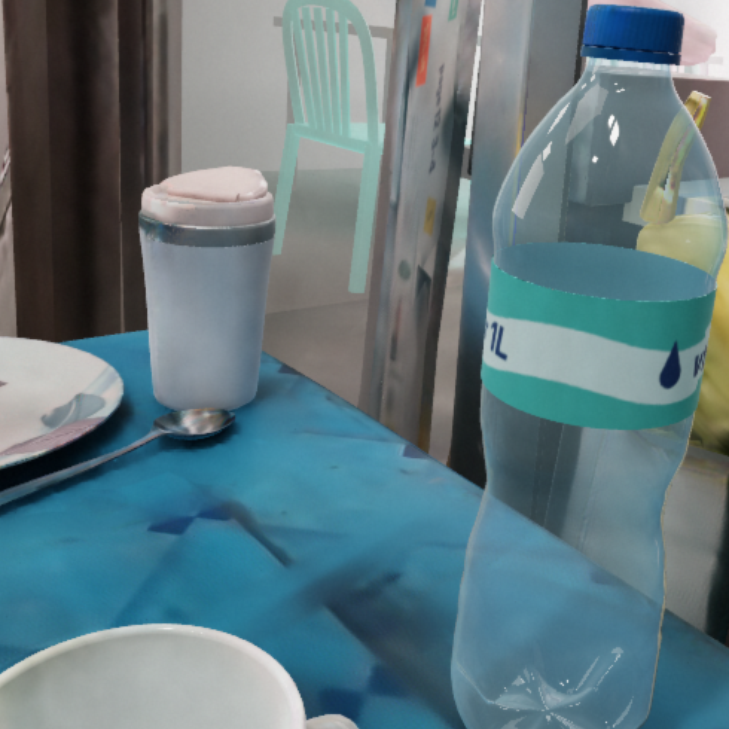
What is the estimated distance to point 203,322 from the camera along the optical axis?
619 mm

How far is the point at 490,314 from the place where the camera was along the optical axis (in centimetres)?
30.9

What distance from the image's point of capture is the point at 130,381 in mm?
698

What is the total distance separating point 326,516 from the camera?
52.7 centimetres

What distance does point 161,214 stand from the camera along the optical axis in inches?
23.55

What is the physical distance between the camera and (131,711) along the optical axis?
293 mm

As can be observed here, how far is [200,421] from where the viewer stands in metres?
0.629

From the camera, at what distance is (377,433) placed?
2.066ft

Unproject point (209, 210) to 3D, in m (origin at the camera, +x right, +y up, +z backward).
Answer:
(-0.095, 0.099, -0.590)

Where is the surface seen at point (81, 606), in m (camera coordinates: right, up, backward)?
(-0.125, -0.107, -0.448)
